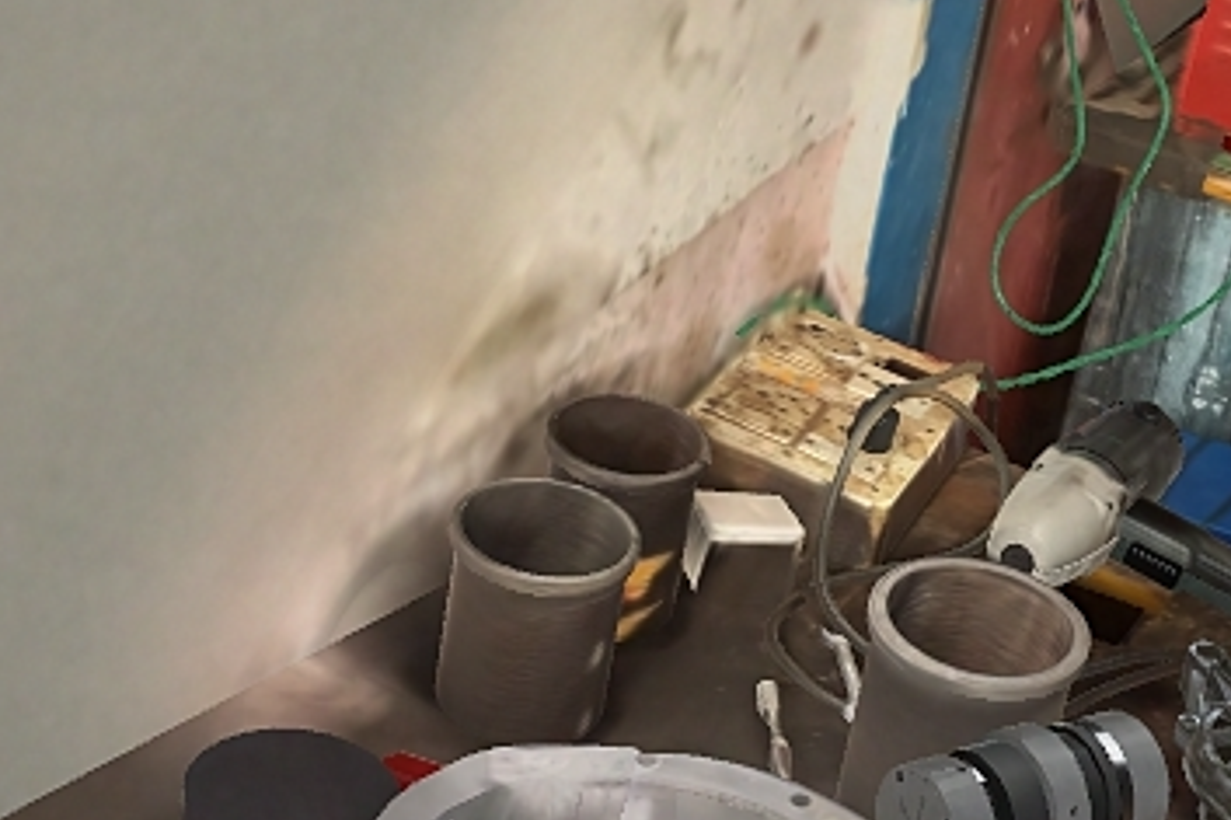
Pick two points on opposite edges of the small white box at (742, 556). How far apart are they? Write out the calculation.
Real span ~ 7.3 cm
Edge pixels: (740, 602), (747, 492)
Apparent span = sqrt((747 - 740)**2 + (602 - 492)**2) = 110 px
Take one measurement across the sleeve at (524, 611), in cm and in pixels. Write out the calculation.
Real span ~ 10.0 cm
Edge pixels: (447, 604), (620, 620)
Apparent span = sqrt((620 - 447)**2 + (620 - 604)**2) = 174 px
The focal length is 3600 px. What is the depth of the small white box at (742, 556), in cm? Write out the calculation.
Depth = focal length * real span / apparent span = 3600 * 7.3 / 110 = 238.9 cm
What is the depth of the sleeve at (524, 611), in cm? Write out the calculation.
Depth = focal length * real span / apparent span = 3600 * 10.0 / 174 = 206.9 cm
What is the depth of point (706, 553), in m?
2.233
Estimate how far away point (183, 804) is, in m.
1.891
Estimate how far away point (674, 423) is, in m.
2.205
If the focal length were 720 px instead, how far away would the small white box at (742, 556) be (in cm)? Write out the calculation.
Depth = focal length * real span / apparent span = 720 * 7.3 / 110 = 47.8 cm
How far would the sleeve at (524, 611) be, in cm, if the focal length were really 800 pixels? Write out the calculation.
Depth = focal length * real span / apparent span = 800 * 10.0 / 174 = 46.0 cm
